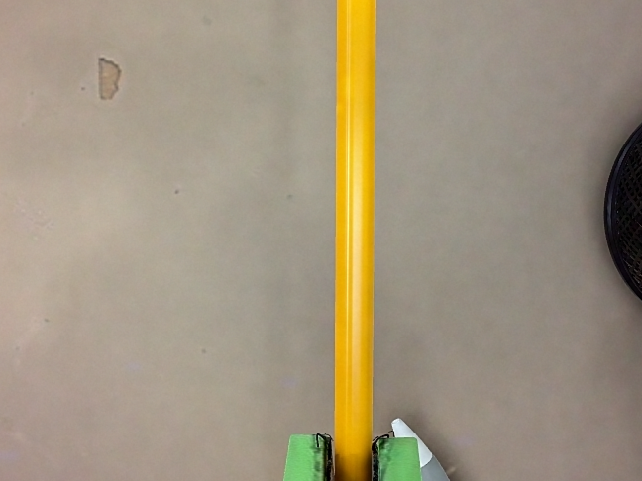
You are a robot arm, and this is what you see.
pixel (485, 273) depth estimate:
26 cm
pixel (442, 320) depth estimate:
26 cm
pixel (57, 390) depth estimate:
25 cm
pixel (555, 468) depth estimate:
26 cm
